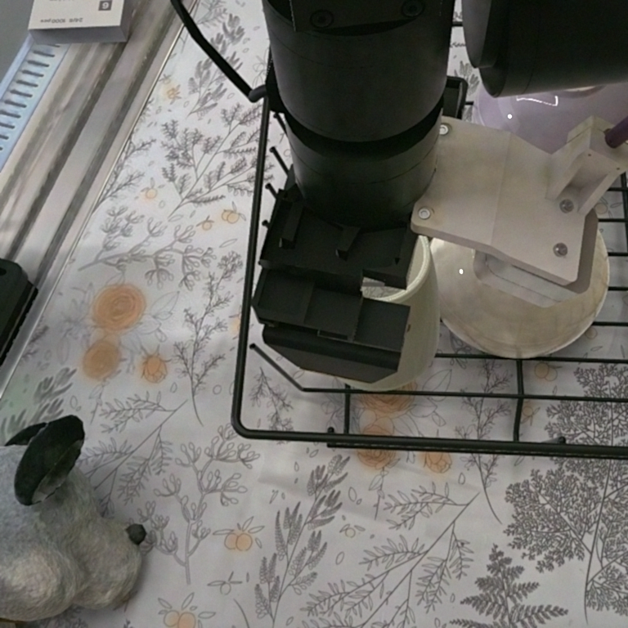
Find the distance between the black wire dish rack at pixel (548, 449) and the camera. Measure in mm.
349 mm
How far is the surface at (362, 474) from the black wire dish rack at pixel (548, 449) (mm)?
151 mm
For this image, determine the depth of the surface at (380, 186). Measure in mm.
260 mm
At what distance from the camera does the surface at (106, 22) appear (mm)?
608 mm
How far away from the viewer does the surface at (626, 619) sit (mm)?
425 mm
